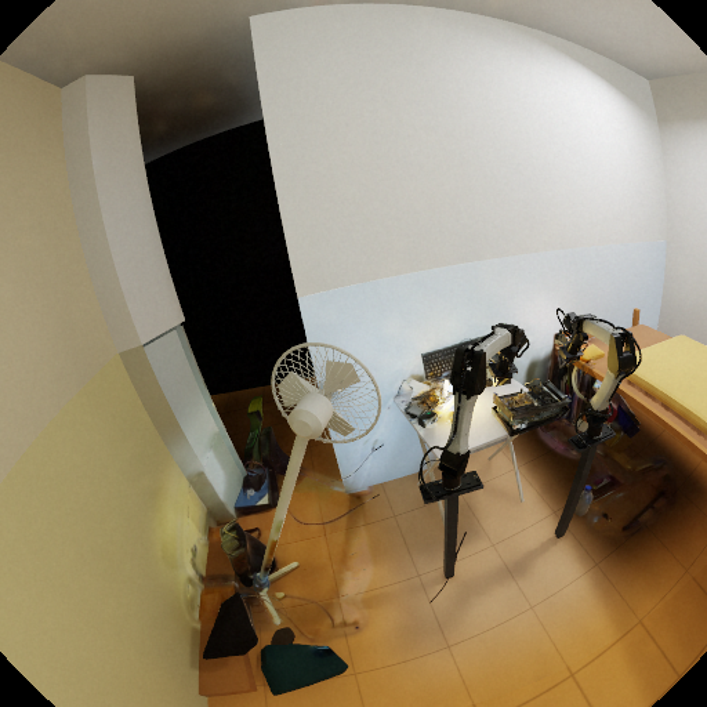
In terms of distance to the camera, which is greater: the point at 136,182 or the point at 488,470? the point at 488,470
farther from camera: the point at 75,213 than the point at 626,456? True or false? false
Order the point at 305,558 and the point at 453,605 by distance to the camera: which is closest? the point at 453,605
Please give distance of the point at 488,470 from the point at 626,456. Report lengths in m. 1.00 m
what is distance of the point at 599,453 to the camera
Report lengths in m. 1.58 m
